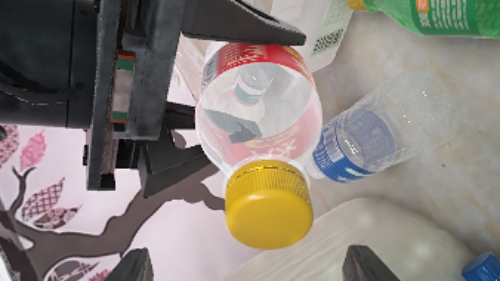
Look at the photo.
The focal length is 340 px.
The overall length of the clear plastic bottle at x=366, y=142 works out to 5.1 inches.
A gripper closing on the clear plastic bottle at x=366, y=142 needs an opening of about 2.4 inches.
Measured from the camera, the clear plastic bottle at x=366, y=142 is 10.6 inches away.
